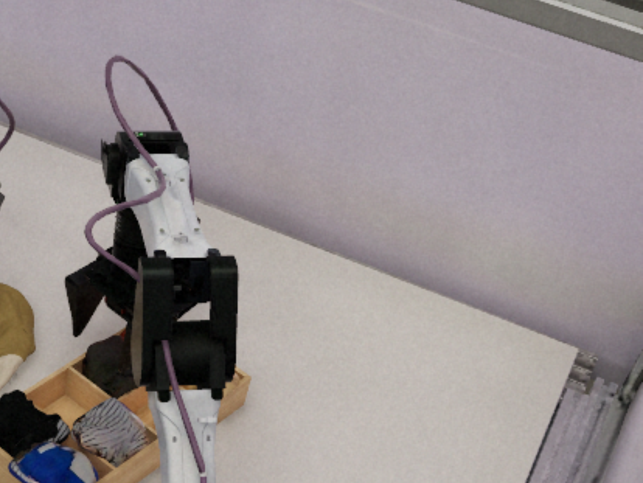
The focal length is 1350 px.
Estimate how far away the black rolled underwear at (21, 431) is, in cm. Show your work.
Physical size ~ 6.1 cm
Endpoints: (5, 451), (39, 410)
Size in pixels = sqrt((39 - 5)**2 + (451 - 410)**2) = 53 px
Distance from the camera = focal length * physical size / size in pixels = 1350 * 6.1 / 53 = 155.4 cm
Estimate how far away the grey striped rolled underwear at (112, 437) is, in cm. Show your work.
Physical size ~ 7.4 cm
Endpoints: (92, 408), (128, 459)
Size in pixels = sqrt((128 - 92)**2 + (459 - 408)**2) = 62 px
Distance from the camera = focal length * physical size / size in pixels = 1350 * 7.4 / 62 = 161.1 cm
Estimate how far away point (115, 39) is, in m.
1.878
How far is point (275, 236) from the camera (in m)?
1.902
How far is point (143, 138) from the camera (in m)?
1.395
